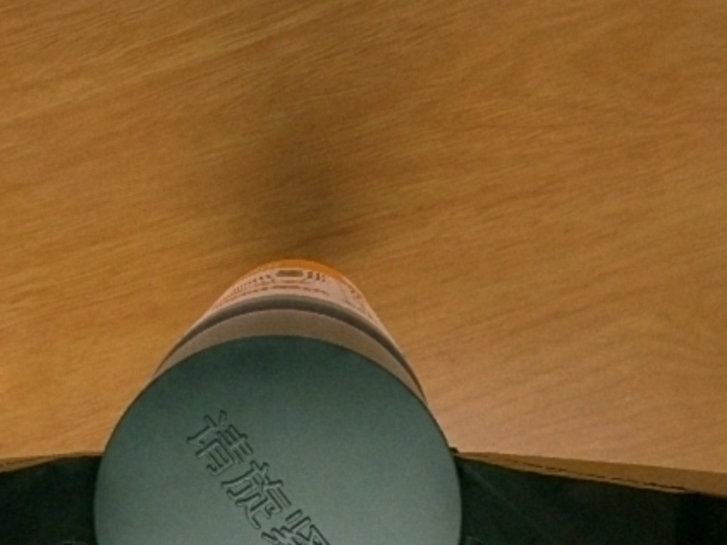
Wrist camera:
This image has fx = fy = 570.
### Ranking the spot at pixel <18, 423> and the spot at pixel <158, 514> by distance from the camera, which comes out farther?
The spot at pixel <18, 423>.

### what's the real distance the spot at pixel <578, 79> to the spot at pixel <18, 423>
(in cm)
27.2 centimeters.

### Compute the depth of the spot at pixel <578, 79> in camera coordinates. (in cm)
23.5 centimeters.

